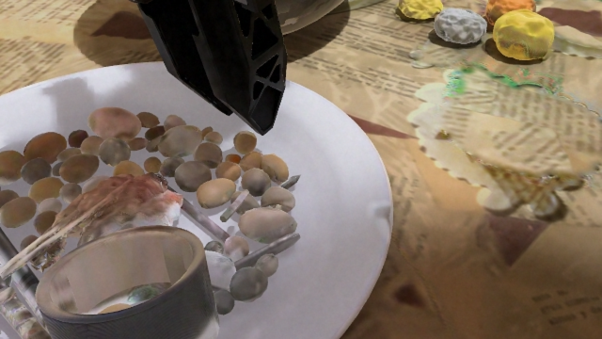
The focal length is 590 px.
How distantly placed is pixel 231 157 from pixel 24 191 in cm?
7.6

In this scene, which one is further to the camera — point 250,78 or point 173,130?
point 173,130

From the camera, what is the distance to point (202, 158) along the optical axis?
21.6cm

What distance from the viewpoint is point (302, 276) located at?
172 millimetres

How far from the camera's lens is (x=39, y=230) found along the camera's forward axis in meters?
0.190

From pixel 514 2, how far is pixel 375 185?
0.563ft

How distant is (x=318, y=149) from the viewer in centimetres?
21.2

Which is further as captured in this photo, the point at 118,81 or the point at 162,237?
the point at 118,81

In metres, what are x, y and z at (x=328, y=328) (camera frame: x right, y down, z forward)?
(0.007, 0.040, 0.147)

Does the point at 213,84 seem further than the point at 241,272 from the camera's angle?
Yes

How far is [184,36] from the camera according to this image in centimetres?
19.6

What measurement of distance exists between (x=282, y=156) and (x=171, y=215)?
5.1 centimetres

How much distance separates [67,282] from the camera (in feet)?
0.502

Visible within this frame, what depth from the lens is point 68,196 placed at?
20.4 centimetres

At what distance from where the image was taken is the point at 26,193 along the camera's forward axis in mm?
213

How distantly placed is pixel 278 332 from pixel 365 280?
2.8 cm

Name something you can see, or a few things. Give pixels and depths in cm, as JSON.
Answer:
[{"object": "pebble", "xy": [185, 172], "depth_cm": 20.5}, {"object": "brown stone", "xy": [242, 141], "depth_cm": 22.3}]

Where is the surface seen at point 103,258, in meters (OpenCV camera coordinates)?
(-0.054, 0.025, 0.162)
